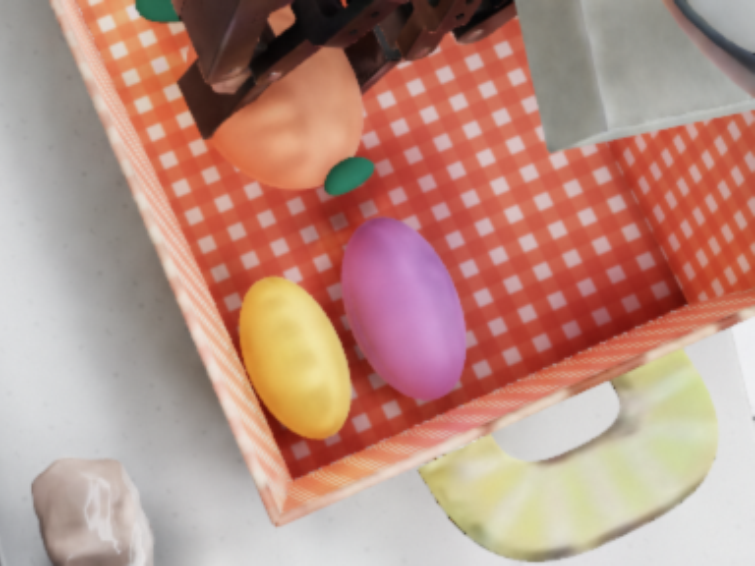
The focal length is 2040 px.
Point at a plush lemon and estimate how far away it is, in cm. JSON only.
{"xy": [295, 329], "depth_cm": 61.3}
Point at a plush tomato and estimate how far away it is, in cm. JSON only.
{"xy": [307, 103], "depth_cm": 60.5}
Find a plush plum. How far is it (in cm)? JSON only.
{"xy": [390, 295], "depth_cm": 61.7}
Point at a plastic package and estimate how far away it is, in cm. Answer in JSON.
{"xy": [75, 494], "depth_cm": 55.5}
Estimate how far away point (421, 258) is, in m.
0.62
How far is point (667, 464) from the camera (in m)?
0.54
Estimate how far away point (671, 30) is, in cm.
45.6
